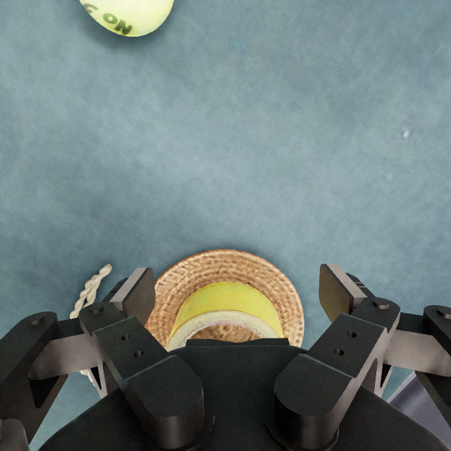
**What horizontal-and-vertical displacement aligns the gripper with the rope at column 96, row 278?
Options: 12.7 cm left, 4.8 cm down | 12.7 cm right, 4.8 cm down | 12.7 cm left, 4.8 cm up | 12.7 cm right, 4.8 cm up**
12.7 cm left, 4.8 cm down

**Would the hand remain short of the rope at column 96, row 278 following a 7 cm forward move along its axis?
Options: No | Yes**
Yes

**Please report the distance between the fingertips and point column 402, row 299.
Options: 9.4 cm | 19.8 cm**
19.8 cm

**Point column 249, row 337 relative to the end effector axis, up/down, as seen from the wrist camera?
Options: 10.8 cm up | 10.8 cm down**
10.8 cm down

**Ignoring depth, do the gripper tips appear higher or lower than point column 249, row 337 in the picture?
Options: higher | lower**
higher

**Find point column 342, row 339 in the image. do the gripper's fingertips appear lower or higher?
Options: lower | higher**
higher

